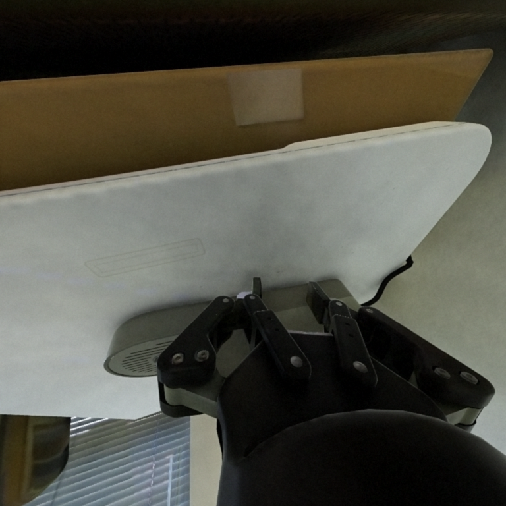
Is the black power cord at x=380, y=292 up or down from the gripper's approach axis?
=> The gripper should go down.
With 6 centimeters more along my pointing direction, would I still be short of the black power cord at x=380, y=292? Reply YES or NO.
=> YES
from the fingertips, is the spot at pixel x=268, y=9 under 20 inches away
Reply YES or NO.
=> YES
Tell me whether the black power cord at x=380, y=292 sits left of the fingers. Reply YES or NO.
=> NO
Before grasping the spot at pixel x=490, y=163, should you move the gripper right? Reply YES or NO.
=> YES
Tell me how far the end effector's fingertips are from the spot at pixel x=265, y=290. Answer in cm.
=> 3.3 centimeters, roughly.
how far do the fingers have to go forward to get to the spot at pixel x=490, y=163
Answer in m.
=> The spot at pixel x=490, y=163: 0.153 meters.
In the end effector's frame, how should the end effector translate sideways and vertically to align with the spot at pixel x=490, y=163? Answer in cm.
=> You'd move 35.3 centimeters to the right and 14.4 centimeters up.
